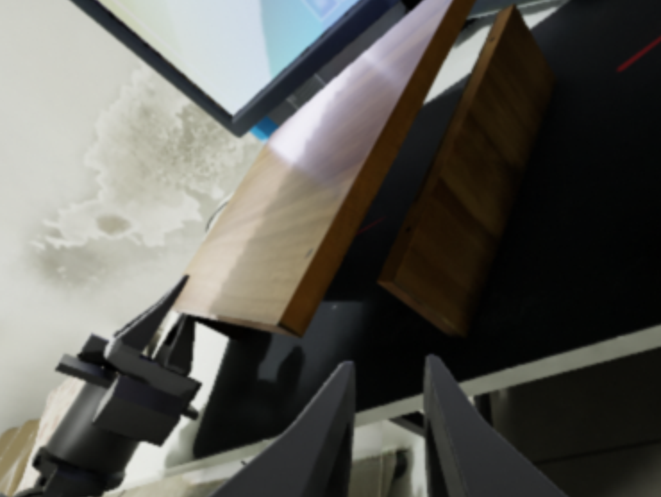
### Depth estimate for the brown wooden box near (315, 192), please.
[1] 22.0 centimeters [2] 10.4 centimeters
1

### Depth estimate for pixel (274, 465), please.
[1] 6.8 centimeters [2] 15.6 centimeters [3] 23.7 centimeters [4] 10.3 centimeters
1

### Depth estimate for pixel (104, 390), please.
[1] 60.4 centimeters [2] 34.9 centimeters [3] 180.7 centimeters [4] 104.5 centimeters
2

